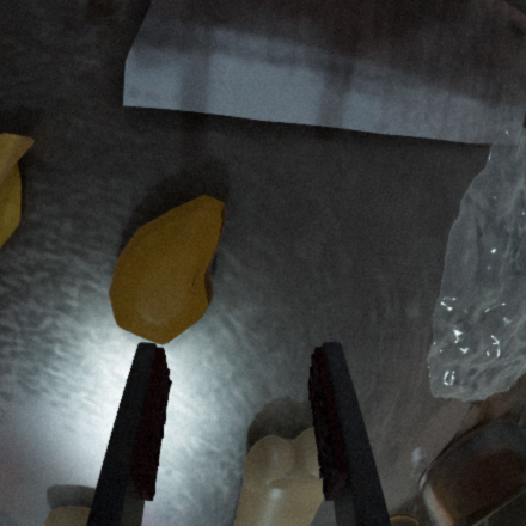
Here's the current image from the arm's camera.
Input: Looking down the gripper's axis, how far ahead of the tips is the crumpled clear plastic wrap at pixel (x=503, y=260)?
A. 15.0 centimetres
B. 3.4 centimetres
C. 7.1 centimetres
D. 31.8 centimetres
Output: C
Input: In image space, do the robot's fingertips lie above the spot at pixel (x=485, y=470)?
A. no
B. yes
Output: B
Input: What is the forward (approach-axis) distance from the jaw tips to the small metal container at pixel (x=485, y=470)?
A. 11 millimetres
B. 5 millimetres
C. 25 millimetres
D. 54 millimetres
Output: C
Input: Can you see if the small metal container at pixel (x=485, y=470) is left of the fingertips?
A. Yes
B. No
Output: B
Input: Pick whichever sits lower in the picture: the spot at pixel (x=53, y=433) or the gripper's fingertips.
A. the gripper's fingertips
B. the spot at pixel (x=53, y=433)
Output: B
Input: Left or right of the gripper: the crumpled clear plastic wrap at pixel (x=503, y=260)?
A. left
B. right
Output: B
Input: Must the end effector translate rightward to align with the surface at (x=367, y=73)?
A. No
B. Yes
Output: B
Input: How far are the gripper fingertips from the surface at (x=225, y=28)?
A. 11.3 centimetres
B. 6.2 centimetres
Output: A
